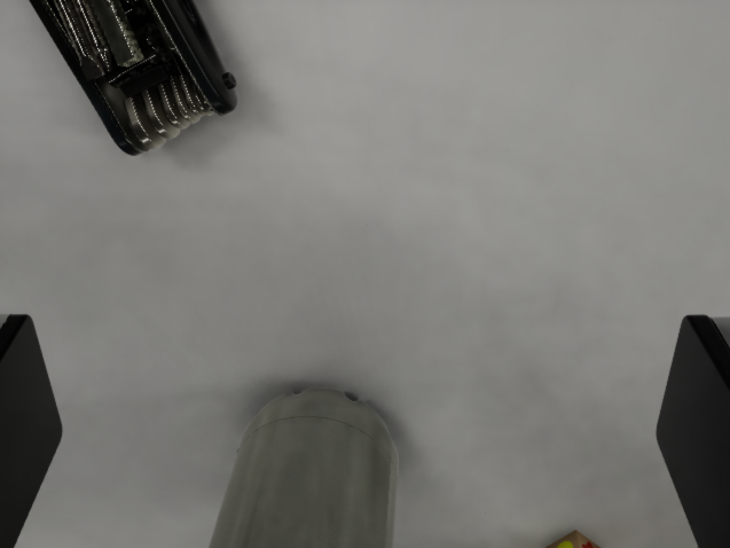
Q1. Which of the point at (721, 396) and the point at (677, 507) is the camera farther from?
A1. The point at (677, 507).

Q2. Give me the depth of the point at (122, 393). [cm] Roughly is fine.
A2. 37 cm.

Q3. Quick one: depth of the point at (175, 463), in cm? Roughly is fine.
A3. 39 cm.

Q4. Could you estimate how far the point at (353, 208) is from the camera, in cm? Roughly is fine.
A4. 31 cm.

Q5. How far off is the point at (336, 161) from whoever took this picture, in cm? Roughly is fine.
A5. 30 cm.

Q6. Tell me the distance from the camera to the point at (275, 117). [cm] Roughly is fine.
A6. 30 cm.

